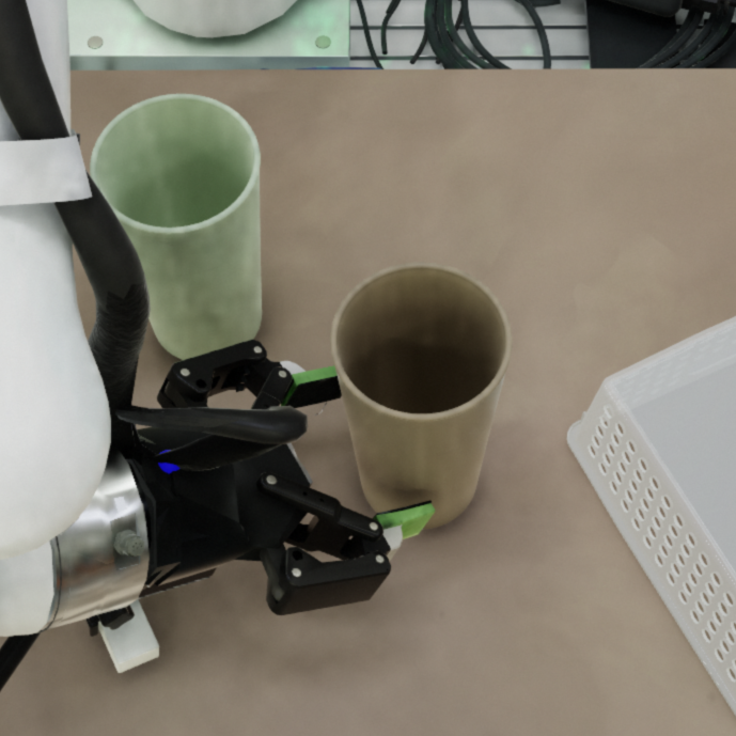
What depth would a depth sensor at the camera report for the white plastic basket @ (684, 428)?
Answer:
Approximately 875 mm
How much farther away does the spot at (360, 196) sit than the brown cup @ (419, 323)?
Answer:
Approximately 173 mm
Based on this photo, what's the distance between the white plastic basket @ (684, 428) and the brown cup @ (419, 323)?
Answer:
Approximately 149 mm
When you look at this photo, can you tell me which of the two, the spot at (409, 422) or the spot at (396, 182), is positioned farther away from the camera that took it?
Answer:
The spot at (396, 182)
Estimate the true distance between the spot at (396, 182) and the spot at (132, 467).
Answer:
Approximately 339 mm
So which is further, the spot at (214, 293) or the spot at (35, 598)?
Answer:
The spot at (214, 293)
